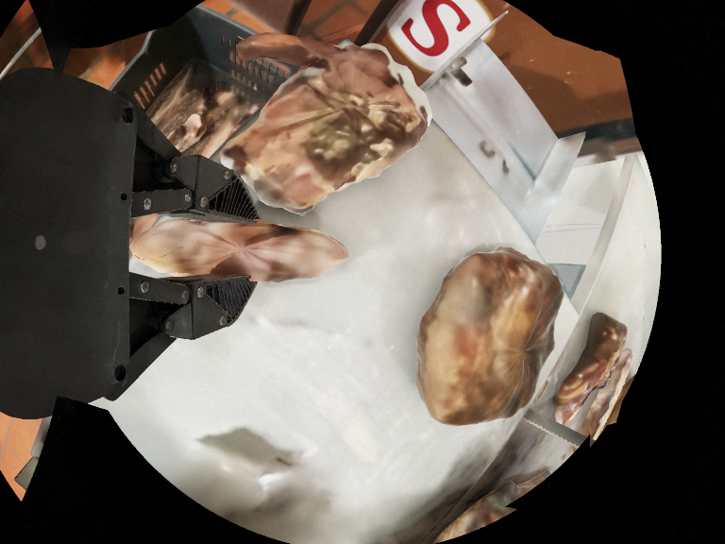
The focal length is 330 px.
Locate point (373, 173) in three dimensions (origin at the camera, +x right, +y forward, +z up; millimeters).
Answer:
(8, 227, 70)

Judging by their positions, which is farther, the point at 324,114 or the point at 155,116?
the point at 155,116

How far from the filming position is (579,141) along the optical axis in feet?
1.398

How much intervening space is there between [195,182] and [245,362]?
14.4 cm

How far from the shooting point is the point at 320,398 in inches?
9.58

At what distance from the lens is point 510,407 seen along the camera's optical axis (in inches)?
9.54

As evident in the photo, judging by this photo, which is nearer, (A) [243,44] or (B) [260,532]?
(A) [243,44]

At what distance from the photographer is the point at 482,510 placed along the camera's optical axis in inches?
11.68

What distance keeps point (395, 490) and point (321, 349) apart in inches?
6.81

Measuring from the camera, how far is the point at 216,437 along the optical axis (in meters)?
0.215

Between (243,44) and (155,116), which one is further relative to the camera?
(155,116)

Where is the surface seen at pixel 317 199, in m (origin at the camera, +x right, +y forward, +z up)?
(-0.030, 0.214, 0.048)

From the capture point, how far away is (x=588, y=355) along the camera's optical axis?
0.351 m

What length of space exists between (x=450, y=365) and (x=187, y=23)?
2.457 feet

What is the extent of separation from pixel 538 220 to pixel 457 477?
340mm

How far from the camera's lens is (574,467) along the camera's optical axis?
12 millimetres

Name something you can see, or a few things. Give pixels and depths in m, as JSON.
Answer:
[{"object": "cut rib", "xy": [284, 246], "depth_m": 0.189}, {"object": "saw blade", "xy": [562, 429], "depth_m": 0.284}, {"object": "pinkish-brown meat slab", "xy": [381, 117], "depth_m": 0.212}]

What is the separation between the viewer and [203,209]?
0.128 metres
